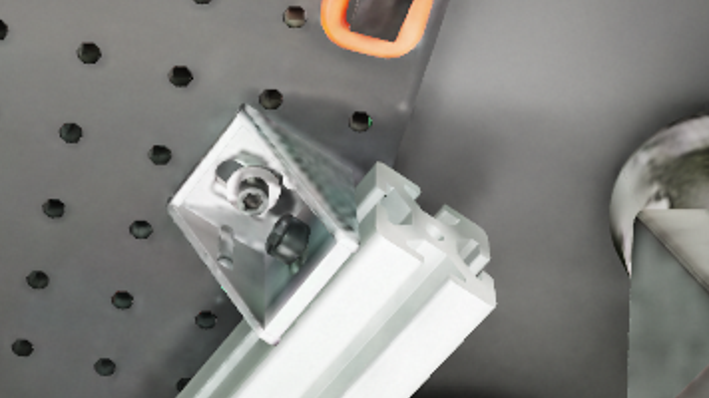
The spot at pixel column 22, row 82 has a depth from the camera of 413 mm.
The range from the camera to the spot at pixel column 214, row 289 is 447 mm.
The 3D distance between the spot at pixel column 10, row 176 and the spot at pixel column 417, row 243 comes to 118 mm.
